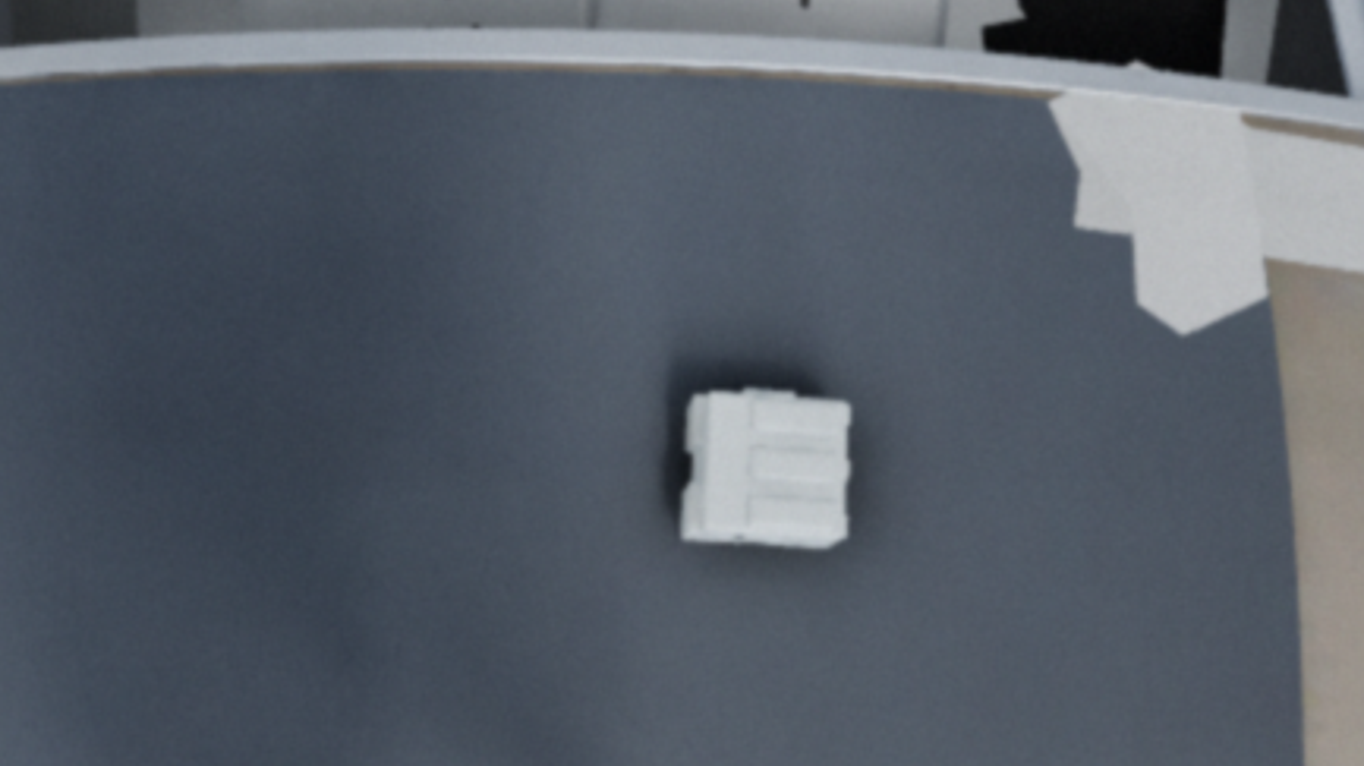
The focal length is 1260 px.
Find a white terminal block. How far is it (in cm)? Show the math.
Pixel: (773, 455)
Edge pixels: (693, 463), (850, 472)
Apparent size = √((850 - 693)² + (472 - 463)²) = 157 px
True size ≈ 2.5 cm
Depth = focal length × true size / apparent size = 1260 × 2.5 / 157 = 20.1 cm
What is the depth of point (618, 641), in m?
0.203
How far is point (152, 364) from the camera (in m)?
0.207
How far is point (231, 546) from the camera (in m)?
0.202
